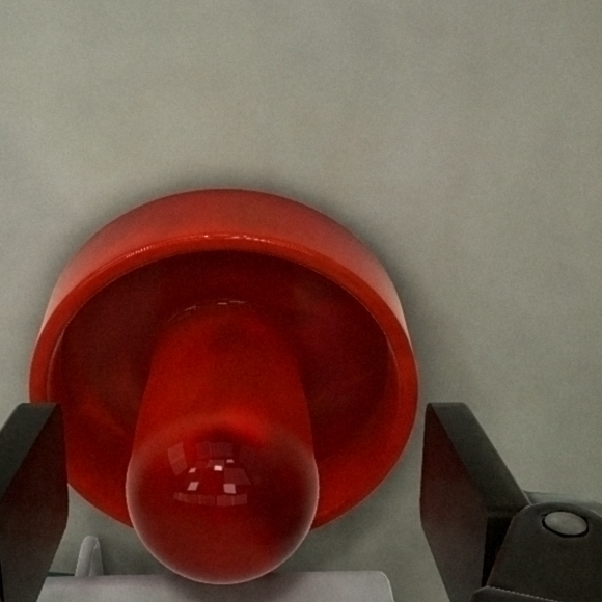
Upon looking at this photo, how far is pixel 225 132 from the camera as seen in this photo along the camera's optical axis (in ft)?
0.548

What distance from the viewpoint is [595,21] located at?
161mm

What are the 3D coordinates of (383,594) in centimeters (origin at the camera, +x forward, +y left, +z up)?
(17.5, -1.6, -5.6)

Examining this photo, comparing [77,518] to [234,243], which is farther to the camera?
[77,518]

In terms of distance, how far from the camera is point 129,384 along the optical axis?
0.610 feet

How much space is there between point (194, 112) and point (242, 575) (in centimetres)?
8.1

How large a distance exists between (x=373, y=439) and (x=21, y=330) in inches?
3.00

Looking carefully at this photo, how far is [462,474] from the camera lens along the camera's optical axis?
0.124 meters

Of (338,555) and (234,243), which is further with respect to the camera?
(338,555)

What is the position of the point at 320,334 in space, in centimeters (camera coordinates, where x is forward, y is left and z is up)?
(18.2, -0.4, -0.7)

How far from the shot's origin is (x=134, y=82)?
0.161 m

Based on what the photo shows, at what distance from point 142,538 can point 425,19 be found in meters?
0.100

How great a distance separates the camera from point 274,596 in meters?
0.173

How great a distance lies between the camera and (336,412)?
0.632 feet

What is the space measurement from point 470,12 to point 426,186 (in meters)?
0.033

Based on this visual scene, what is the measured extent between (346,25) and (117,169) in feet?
0.161

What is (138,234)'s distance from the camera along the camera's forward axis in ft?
0.525

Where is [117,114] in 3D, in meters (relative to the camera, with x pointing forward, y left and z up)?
(0.164, 0.033, 0.034)

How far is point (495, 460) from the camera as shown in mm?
124
